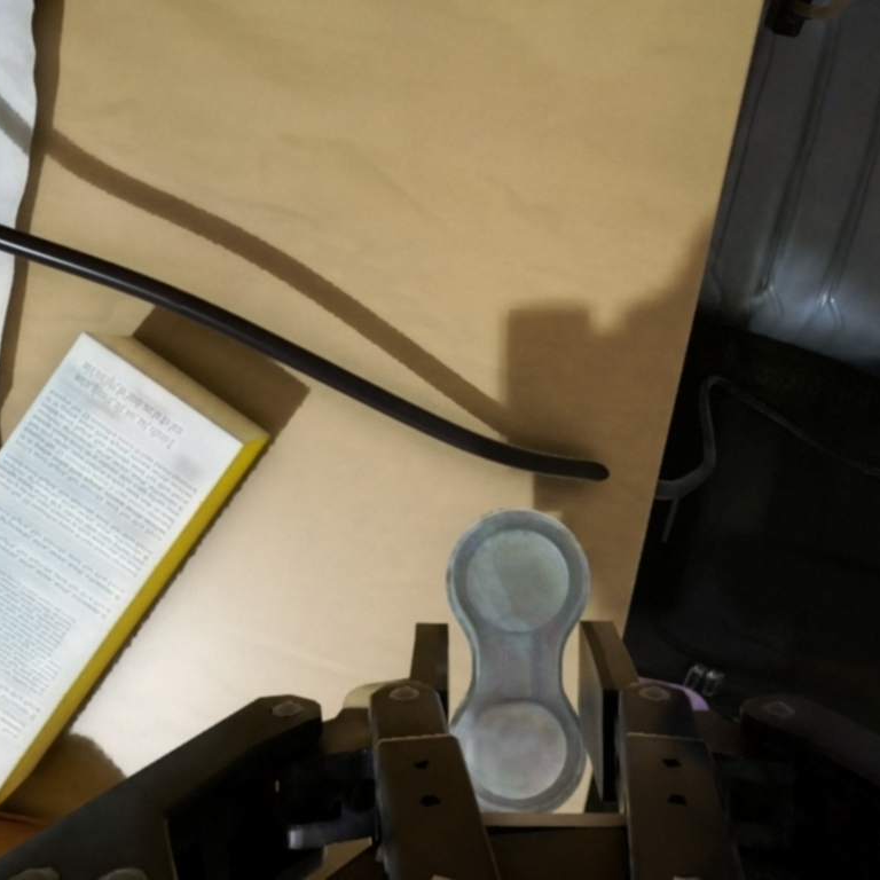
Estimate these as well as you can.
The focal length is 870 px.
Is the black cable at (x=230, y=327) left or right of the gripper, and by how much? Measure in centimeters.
7 cm to the left
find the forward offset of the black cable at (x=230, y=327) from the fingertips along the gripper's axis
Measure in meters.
0.04 m
